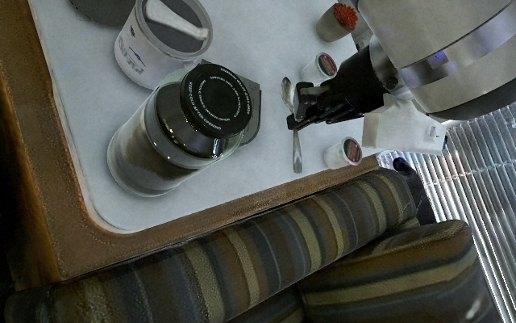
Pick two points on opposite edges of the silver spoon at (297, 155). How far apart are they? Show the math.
Physical size: about 6.6 cm
Edges: (297, 130), (297, 173)
Size in pixels = 173 - 130 = 43 px
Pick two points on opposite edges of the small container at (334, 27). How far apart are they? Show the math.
Physical size: about 6.0 cm
Edges: (325, 11), (348, 33)
Size in pixels = sqrt((348 - 325)^2 + (33 - 11)^2) = 32 px
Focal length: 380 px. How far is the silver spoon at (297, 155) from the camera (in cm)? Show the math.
Depth = focal length * physical size / size in pixels = 380 * 6.6 / 43 = 58.3 cm
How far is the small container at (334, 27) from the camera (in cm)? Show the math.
Depth = focal length * physical size / size in pixels = 380 * 6.0 / 32 = 71.2 cm
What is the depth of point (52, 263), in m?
0.441
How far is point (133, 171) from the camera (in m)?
0.393
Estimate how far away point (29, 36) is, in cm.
46.5
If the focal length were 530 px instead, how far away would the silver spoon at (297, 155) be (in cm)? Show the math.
Depth = focal length * physical size / size in pixels = 530 * 6.6 / 43 = 81.3 cm
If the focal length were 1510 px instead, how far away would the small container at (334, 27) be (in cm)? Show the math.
Depth = focal length * physical size / size in pixels = 1510 * 6.0 / 32 = 283.1 cm
